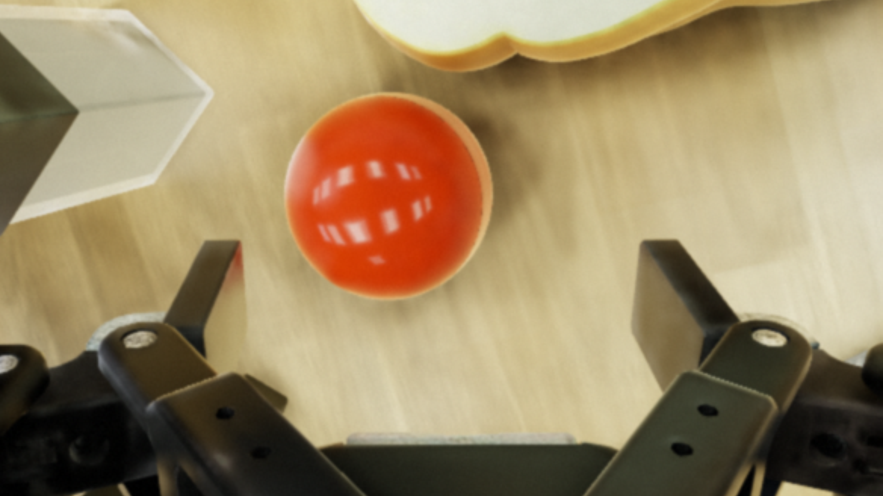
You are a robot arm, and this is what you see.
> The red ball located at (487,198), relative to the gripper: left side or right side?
Right.
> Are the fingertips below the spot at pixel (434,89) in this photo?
Yes.
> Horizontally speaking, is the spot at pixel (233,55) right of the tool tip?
No.
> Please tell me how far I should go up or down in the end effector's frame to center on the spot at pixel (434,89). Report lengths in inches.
Up: 0.7 inches.
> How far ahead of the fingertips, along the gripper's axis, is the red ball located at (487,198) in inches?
Around 1.8 inches.
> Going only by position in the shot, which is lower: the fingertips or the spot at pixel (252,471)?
The spot at pixel (252,471).
